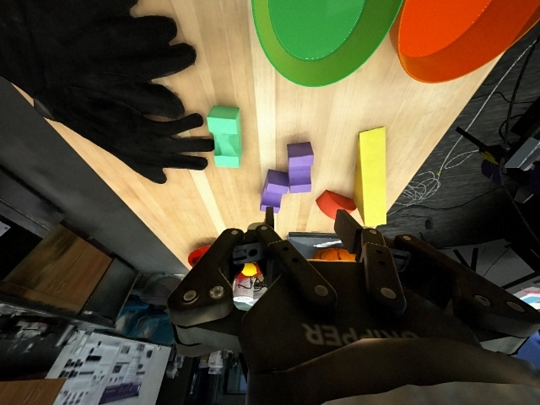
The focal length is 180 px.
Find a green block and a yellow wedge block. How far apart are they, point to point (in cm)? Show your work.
Green block: at (217, 122), depth ~ 22.4 cm
Yellow wedge block: at (367, 190), depth ~ 30.2 cm
Gap in the image plane ~ 24.3 cm
Depth gap = 30.2 - 22.4 = 7.8 cm
Distance = sqrt(gap in the image plane**2 + depth gap**2) = sqrt(24.3**2 + 7.8**2) = 25.5 cm
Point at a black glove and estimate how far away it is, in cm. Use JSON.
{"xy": [80, 114], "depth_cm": 23.5}
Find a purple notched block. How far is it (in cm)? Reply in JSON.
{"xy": [277, 178], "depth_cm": 31.2}
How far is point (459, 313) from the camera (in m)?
0.073
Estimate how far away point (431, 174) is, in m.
1.556
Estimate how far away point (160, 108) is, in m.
0.238
